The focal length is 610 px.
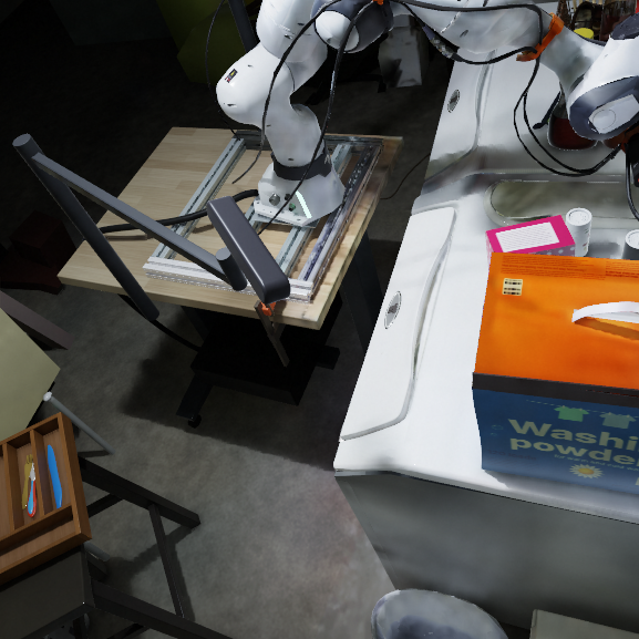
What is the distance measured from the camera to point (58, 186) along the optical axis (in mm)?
1148

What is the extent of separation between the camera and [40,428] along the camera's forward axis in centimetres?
141.9

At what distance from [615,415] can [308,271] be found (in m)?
0.763

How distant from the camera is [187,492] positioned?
2.053 meters

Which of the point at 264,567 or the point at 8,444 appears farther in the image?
the point at 264,567

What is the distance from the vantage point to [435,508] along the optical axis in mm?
1042

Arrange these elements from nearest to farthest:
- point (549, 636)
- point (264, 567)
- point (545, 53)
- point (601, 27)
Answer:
1. point (545, 53)
2. point (549, 636)
3. point (601, 27)
4. point (264, 567)

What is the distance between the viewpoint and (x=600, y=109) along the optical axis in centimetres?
85.4

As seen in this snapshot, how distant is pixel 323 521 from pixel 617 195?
1248mm

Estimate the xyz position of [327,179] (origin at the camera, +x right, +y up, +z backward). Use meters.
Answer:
(0.017, 0.308, -1.337)

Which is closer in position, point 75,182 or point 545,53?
point 545,53

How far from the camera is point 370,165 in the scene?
148.8 centimetres

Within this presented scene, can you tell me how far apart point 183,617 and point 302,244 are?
97.5 centimetres

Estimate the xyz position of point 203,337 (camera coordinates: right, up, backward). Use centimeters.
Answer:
(-40.6, -6.0, -214.0)

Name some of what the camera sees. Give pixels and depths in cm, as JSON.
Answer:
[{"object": "black stool", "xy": [27, 619], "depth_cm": 119.9}, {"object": "wire basket", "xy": [564, 10], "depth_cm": 148.8}, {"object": "open container", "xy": [420, 628], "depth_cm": 160.1}, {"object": "white appliance", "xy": [462, 141], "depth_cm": 142.2}]

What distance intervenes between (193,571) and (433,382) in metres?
1.234

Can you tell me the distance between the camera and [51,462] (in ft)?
4.572

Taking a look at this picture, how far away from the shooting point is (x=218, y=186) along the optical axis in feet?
5.289
